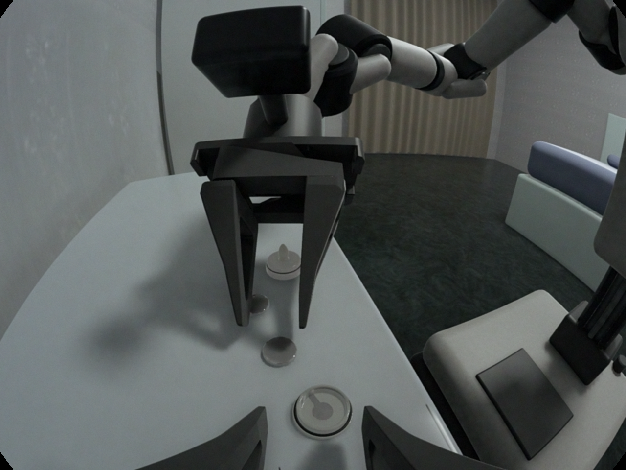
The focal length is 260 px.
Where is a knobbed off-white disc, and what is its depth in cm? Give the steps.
Pixel: (282, 259)
Opposite edges: (271, 277), (296, 253)
Span in pixels = √((296 − 271)² + (277 − 253)²) = 35 px
Real span ≈ 2.9 cm
Depth = focal length × real span ÷ span in pixels = 260 × 2.9 ÷ 35 = 21.5 cm
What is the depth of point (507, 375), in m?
0.34
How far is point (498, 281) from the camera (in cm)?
85.7
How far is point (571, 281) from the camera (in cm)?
80.2
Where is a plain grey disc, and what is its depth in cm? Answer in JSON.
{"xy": [278, 353], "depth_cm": 13.6}
